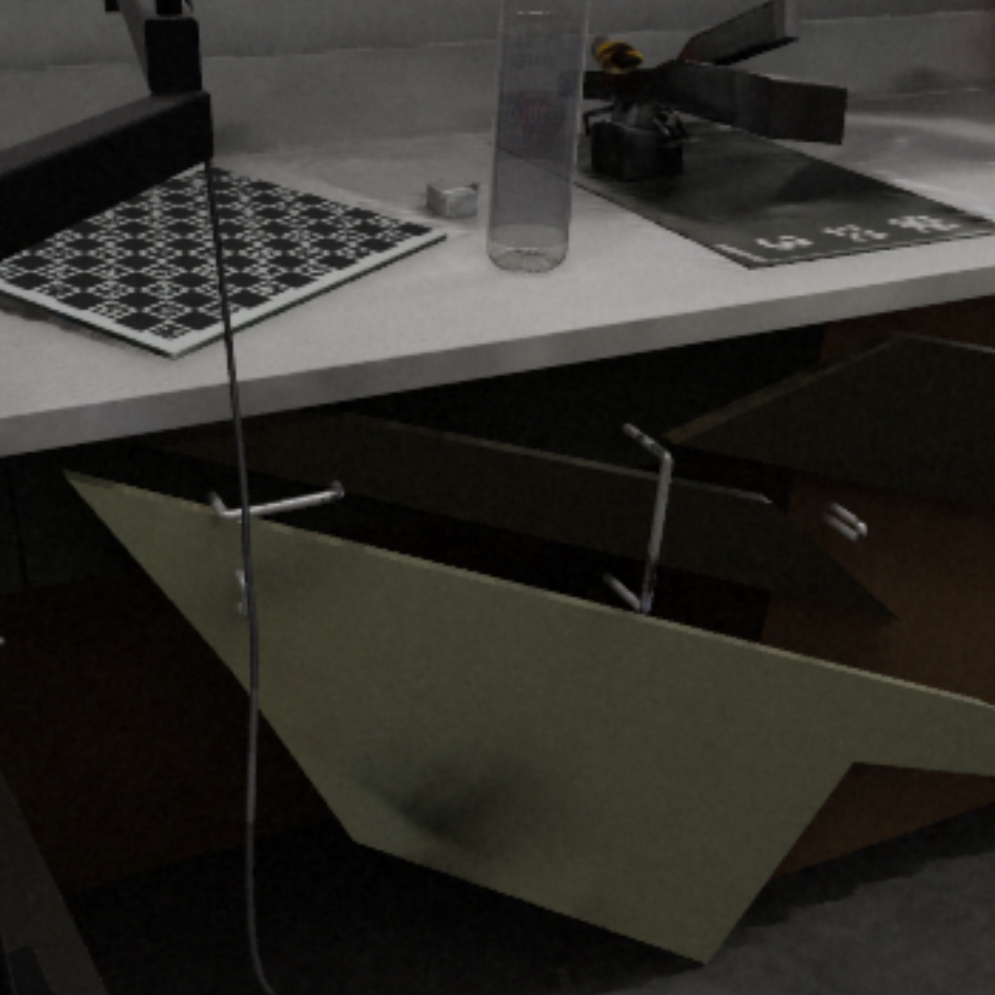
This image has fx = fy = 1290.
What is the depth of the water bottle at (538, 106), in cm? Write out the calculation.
True size ≈ 6.9 cm
Edges: (495, 104), (579, 109)
Apparent size = √((579 - 495)² + (109 - 104)²) = 84 px
Depth = focal length × true size / apparent size = 1290 × 6.9 / 84 = 106.0 cm
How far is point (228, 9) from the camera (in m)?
1.39
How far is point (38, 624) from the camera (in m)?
1.46
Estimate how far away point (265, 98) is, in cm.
144.1
